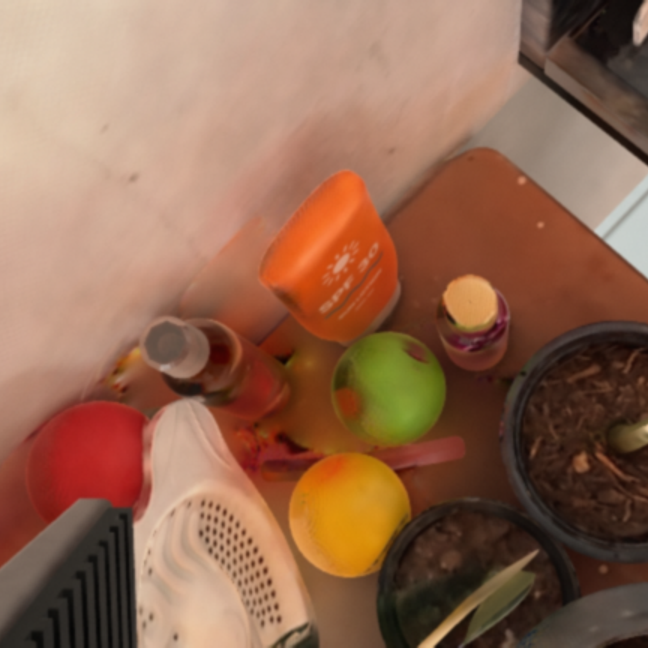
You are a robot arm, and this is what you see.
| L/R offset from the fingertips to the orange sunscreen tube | left: 2.0 cm |
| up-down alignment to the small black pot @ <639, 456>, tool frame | down: 9.2 cm |
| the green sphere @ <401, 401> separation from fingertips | 36.9 cm |
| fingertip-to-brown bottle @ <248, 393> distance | 36.8 cm |
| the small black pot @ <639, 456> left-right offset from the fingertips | right: 15.1 cm |
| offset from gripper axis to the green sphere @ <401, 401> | right: 1.9 cm, down: 6.4 cm |
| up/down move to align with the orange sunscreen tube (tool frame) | up: 1.0 cm |
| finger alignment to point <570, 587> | right: 10.8 cm, down: 15.6 cm |
